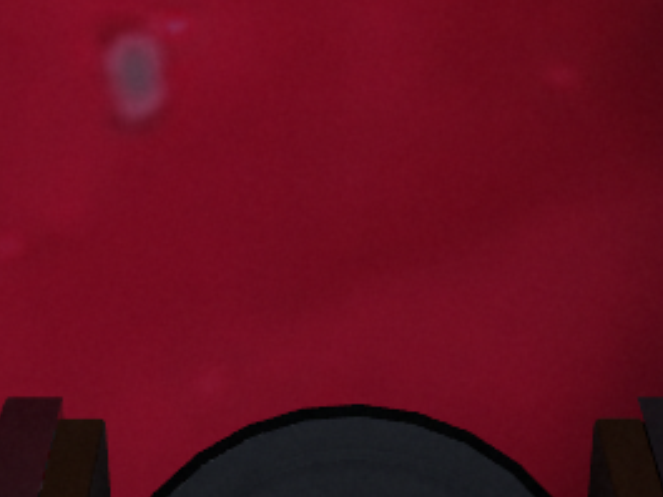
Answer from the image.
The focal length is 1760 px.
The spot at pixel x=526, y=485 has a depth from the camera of 12 cm.
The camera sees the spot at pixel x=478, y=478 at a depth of 12 cm.
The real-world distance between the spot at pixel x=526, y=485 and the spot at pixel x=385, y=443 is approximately 1 cm.
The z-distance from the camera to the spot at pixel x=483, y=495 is 12 cm.
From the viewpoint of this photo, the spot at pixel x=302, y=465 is 12 cm away.
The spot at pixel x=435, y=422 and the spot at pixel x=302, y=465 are 1 cm apart.
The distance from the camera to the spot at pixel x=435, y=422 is 12 cm.
